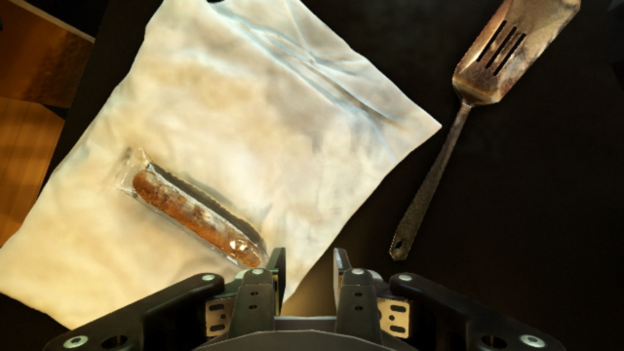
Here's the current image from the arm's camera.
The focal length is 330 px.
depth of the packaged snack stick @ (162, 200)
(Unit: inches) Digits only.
11.5
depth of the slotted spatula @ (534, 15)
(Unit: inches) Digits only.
11.1
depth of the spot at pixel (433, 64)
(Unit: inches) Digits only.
12.7
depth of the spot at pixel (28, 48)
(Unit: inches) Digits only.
17.0
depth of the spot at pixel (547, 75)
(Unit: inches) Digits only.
12.8
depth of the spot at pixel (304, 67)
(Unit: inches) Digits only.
12.1
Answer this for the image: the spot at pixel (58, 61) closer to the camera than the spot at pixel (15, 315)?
no
